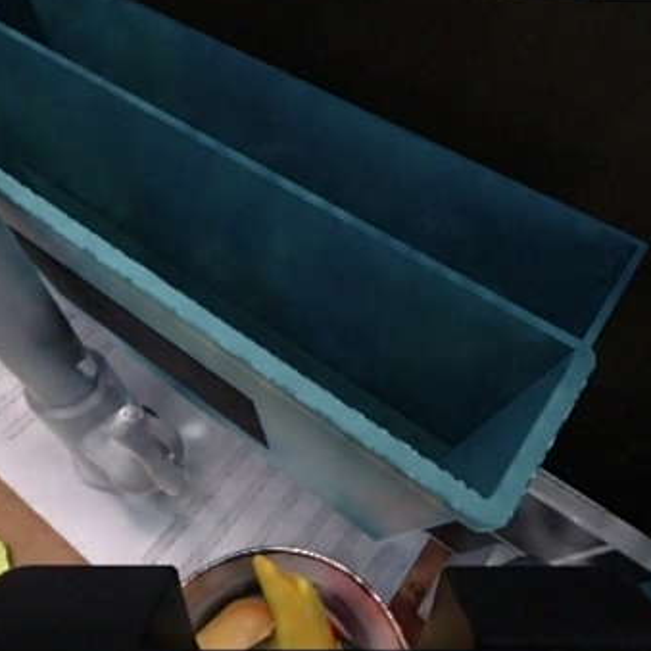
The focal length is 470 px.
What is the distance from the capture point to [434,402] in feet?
0.47

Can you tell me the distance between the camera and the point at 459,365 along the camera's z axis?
0.13 metres

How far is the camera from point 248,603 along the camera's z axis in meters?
0.18

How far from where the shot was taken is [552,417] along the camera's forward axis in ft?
0.30

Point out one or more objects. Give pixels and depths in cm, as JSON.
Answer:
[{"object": "tap lever", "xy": [148, 461], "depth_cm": 17.4}, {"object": "yellow banana", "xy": [300, 628], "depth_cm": 12.9}]

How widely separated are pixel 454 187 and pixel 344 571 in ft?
0.42

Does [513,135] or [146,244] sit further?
[146,244]

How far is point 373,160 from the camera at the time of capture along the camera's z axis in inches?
5.97

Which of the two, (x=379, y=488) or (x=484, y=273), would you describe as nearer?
(x=379, y=488)

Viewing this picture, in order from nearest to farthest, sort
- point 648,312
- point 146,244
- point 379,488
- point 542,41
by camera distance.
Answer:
point 379,488 < point 542,41 < point 648,312 < point 146,244

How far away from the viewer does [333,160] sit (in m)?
0.16

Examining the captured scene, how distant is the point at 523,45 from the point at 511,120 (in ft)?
0.06

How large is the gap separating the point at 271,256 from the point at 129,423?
0.237 feet

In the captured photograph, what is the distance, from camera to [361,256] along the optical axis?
0.12 m

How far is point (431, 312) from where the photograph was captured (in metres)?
0.12

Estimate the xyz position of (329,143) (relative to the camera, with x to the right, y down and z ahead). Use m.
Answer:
(0.000, -0.054, 0.158)

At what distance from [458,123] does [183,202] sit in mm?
92

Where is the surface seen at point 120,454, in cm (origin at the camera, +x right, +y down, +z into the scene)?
(-8.7, 5.5, 18.6)
